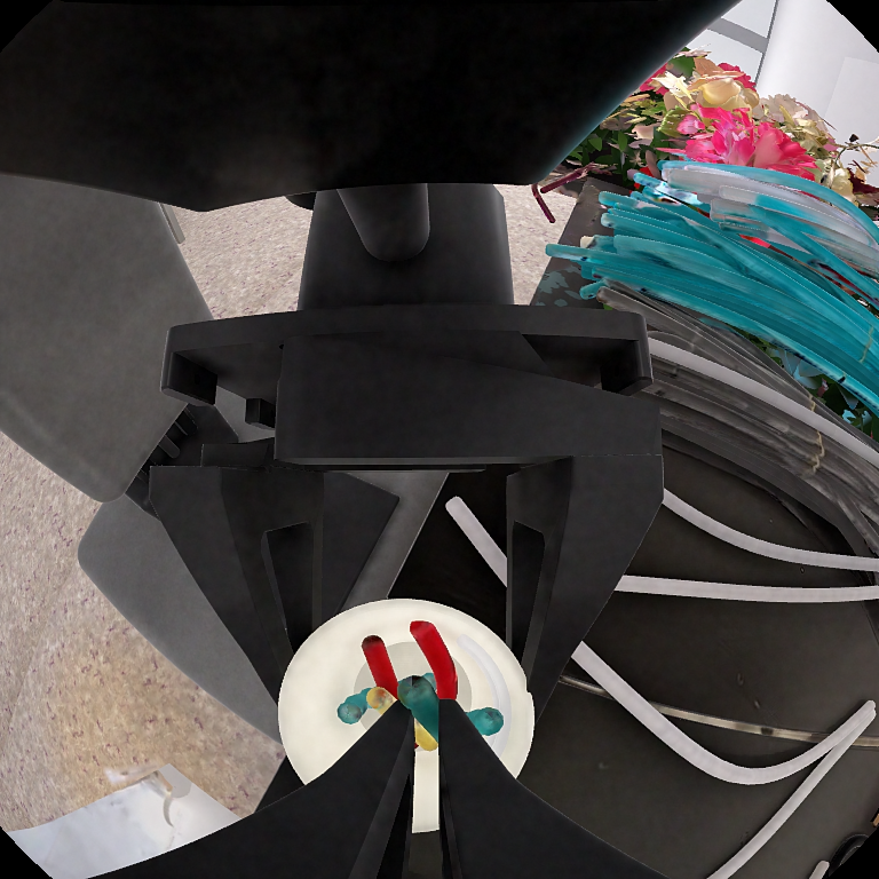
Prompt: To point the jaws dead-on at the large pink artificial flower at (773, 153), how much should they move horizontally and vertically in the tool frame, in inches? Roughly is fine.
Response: right by 7 in and up by 8 in

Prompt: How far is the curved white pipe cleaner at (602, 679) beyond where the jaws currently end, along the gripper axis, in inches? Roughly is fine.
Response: about 2 in

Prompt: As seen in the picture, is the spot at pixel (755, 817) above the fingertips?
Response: no

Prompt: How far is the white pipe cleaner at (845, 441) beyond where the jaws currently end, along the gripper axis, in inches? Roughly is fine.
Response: about 2 in

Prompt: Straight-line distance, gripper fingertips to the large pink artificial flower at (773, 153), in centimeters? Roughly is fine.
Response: about 27 cm

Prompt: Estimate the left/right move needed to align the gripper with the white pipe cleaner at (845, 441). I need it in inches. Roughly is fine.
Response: right by 7 in

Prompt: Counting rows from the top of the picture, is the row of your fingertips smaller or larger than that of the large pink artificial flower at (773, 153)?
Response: larger

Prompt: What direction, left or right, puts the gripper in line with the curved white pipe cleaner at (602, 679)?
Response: right

